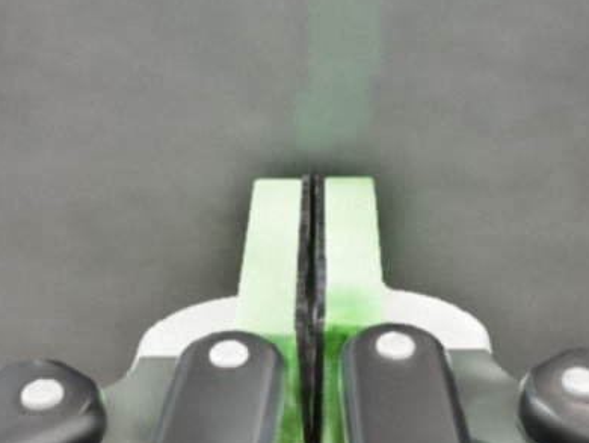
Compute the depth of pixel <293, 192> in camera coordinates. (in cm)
I'd estimate 14.3 centimeters.
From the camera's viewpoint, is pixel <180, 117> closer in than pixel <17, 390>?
nope
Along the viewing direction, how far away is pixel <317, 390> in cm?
It's roughly 12.0 centimeters from the lens.
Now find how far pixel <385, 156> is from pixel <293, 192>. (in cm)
Roughly 1.4 centimeters in a straight line.
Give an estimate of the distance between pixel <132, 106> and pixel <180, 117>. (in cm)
Looks like 0.8 centimeters.
